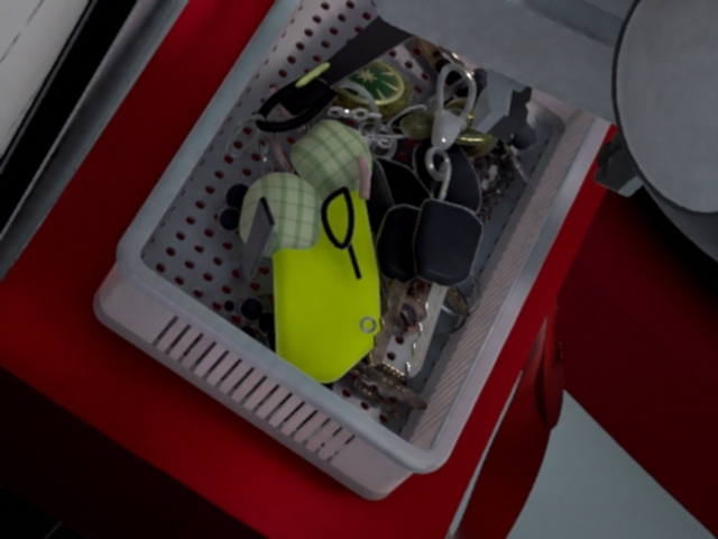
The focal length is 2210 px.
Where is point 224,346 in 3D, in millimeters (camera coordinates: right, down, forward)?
(-51, 29, 846)

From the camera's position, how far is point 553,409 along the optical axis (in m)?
1.139

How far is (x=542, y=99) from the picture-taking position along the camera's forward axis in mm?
1015

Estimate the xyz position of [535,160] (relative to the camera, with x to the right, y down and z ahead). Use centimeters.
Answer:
(8.0, -5.0, 100.7)

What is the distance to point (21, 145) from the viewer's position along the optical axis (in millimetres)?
667

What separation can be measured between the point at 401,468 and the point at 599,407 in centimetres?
85.6

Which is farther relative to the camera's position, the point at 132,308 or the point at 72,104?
the point at 132,308

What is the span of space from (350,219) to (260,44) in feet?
0.276

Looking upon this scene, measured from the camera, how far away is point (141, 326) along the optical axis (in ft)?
2.848

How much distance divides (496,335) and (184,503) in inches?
5.62

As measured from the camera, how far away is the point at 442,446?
86.3 cm

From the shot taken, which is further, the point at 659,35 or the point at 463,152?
the point at 463,152

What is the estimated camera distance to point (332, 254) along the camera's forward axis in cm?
89.0

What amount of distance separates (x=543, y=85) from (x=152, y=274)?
0.169m

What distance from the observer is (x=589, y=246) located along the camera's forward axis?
5.532 ft

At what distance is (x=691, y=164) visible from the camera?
1.877 feet

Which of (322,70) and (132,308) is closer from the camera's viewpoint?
(132,308)

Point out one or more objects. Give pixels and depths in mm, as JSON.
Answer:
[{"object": "keychain", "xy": [314, 335], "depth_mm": 875}, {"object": "black car keys", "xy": [429, 245], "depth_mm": 898}]
